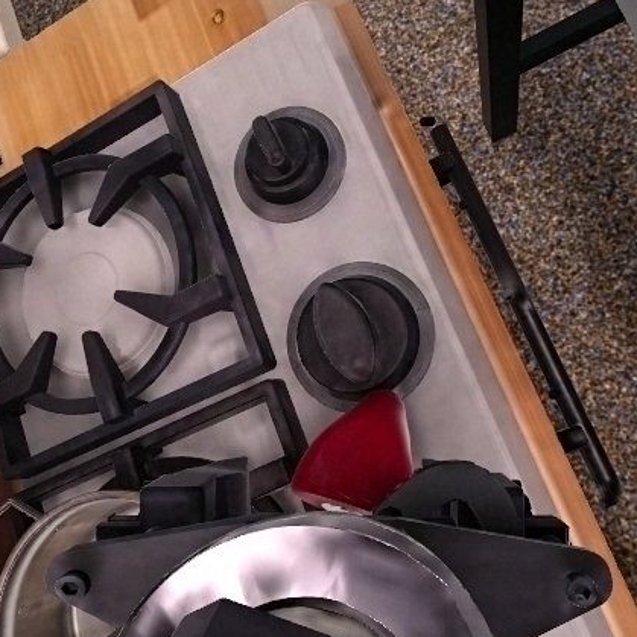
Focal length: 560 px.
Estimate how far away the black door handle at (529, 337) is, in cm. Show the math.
Real size ≈ 20.1 cm
Edges: (430, 133), (611, 506)
Apparent size = sqrt((611 - 430)^2 + (506 - 133)^2) = 415 px
Depth = focal length * real size / apparent size = 560 * 20.1 / 415 = 27.1 cm
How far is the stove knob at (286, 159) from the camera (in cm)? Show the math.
Real size ≈ 3.3 cm
Edges: (284, 205), (288, 117)
Apparent size = sqrt((288 - 284)^2 + (205 - 117)^2) = 88 px
Depth = focal length * real size / apparent size = 560 * 3.3 / 88 = 21.0 cm
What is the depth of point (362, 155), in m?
0.224
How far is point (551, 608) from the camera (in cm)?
10.2
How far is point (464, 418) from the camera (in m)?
0.205
